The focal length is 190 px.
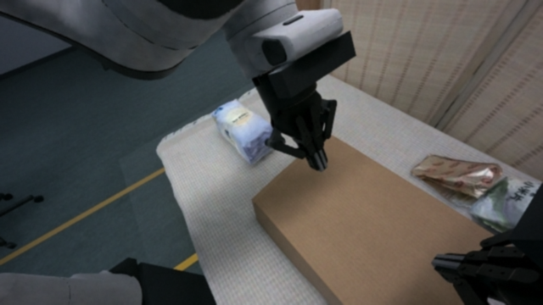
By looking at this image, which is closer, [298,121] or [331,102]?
[298,121]

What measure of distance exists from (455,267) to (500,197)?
32.0cm

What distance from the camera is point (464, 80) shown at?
0.625 m

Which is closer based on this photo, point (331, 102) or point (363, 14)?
point (331, 102)

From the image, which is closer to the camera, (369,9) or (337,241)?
(337,241)

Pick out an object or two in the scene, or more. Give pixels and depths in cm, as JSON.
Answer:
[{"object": "brown snack bag", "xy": [454, 179], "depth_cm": 43.1}, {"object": "wipes pack", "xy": [239, 118], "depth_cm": 57.8}]

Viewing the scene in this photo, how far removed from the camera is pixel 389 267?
304 mm

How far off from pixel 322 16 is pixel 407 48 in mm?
658

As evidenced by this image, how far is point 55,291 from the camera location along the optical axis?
0.288 m

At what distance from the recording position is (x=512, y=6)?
469 mm

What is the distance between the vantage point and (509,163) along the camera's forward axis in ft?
1.894

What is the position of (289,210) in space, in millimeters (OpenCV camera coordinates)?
(36, 115, 383)

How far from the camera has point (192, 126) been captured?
0.746 metres

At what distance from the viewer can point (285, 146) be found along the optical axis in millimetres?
266

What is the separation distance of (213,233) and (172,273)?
22.3 centimetres

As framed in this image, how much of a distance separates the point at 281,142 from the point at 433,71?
70.5 cm

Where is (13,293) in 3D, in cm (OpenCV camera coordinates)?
(-32.7, 17.9, 24.6)

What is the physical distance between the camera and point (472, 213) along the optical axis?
416mm
